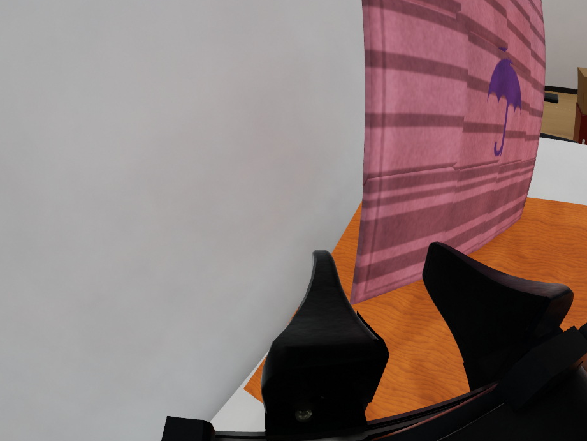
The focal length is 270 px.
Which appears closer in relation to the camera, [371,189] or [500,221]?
[371,189]

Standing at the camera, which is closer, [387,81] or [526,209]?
[387,81]

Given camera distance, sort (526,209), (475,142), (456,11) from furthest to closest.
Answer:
(526,209) > (475,142) > (456,11)

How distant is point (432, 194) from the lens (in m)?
0.135

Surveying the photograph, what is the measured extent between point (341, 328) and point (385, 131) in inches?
3.36

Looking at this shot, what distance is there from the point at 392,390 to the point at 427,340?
0.196ft

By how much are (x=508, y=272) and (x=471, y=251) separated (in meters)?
0.103

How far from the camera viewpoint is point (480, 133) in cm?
13.4

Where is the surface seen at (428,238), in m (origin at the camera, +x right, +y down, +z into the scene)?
(0.081, 0.010, 0.150)

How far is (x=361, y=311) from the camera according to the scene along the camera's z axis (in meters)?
0.290

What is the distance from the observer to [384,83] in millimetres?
98

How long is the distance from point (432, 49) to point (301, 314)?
12.3 cm

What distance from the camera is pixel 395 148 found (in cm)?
11.4

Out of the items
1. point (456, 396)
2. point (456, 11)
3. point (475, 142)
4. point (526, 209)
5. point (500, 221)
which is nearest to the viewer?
point (456, 11)

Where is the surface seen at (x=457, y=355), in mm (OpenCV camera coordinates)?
(156, 125, 205)

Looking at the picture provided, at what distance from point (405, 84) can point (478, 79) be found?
6.1 centimetres

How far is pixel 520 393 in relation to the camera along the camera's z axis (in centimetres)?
2.5

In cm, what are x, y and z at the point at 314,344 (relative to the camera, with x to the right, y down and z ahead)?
(0.4, 2.4, 4.9)

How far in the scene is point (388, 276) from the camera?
0.496 feet

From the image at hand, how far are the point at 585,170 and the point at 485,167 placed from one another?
51.9cm

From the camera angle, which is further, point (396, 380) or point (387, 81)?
point (396, 380)

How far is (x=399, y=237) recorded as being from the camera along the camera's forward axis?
0.458ft

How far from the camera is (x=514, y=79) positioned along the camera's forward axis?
0.136 m
